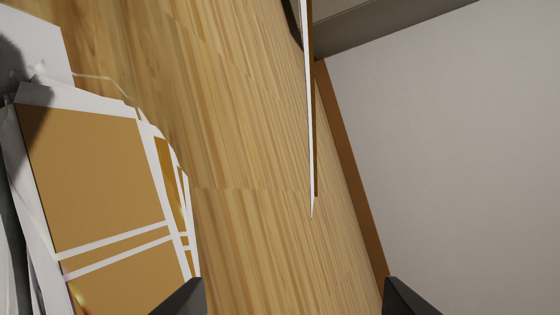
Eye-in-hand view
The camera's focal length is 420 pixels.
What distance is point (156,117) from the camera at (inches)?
Approx. 22 inches
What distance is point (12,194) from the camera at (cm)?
Approx. 29 centimeters
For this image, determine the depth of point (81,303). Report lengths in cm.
Approx. 32 centimeters
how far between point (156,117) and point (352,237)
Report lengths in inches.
Approx. 58 inches
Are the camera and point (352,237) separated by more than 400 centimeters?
No
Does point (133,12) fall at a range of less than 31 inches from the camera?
Yes
